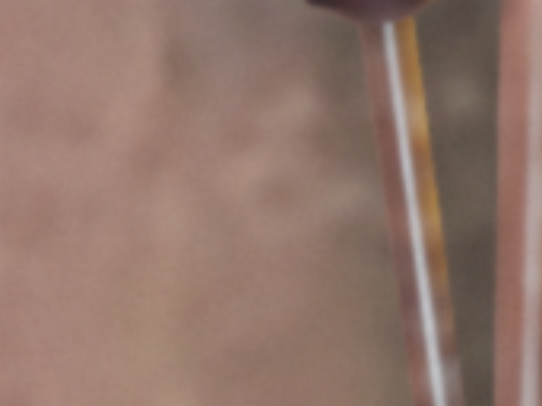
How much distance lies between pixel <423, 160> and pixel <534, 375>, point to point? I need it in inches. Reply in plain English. In the real scene, pixel <423, 160> and pixel <534, 375> are separated by 1 inch, point to point.
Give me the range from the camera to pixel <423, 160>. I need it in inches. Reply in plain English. Pixel <423, 160> is at a depth of 6 inches.
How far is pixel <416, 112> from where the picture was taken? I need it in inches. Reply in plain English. The distance from the camera to pixel <416, 112> is 6 inches.
